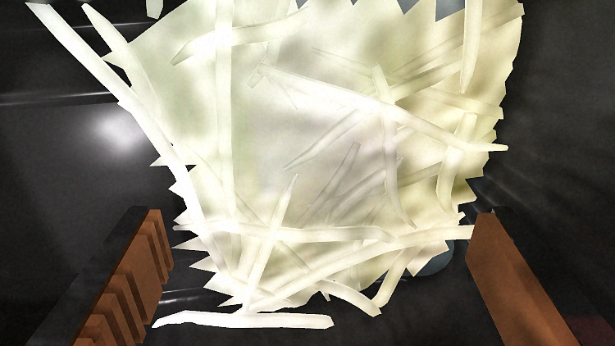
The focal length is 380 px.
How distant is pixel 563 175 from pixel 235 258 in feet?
0.239

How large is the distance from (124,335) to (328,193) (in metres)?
0.049

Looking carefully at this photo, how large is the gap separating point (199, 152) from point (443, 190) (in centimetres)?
5.3

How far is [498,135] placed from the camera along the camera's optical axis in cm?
8.4

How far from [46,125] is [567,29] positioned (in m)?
0.099

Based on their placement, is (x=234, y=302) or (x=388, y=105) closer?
(x=388, y=105)

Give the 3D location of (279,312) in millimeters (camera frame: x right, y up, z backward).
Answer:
(-8, -39, -108)

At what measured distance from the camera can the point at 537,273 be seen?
66 mm

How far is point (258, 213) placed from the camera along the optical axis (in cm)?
9.1

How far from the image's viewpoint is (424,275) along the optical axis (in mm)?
114

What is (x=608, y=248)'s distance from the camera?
66 mm

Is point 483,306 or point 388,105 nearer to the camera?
point 388,105

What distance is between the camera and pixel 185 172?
7.7 centimetres

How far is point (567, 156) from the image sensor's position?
0.228ft

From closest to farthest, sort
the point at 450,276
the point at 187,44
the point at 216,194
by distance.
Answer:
the point at 187,44
the point at 216,194
the point at 450,276

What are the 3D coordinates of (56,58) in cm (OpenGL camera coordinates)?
(-4.8, 2.2, -7.3)

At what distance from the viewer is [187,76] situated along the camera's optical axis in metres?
0.072

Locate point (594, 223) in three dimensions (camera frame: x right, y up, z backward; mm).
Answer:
(51, -9, -67)

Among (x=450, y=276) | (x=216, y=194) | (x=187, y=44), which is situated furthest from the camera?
(x=450, y=276)

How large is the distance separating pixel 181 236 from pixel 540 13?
9.0 centimetres

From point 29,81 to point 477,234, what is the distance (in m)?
0.096

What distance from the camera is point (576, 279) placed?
0.242 ft

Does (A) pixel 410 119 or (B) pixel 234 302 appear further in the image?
(B) pixel 234 302
